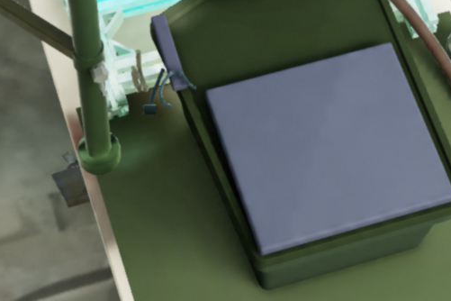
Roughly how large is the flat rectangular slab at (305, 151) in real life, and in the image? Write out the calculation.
Actual size: about 26.0 cm
Opposite edges: (232, 173), (423, 118)
Size in the image = sqrt((423 - 232)^2 + (173 - 118)^2) = 199 px
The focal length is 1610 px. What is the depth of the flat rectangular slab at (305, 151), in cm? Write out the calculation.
Depth = focal length * actual size / size in the image = 1610 * 26.0 / 199 = 210.4 cm
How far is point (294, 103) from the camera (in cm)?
209.7
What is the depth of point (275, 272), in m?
2.121
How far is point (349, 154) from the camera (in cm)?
206.3
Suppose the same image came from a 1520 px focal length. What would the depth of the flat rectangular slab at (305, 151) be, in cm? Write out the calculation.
Depth = focal length * actual size / size in the image = 1520 * 26.0 / 199 = 198.6 cm
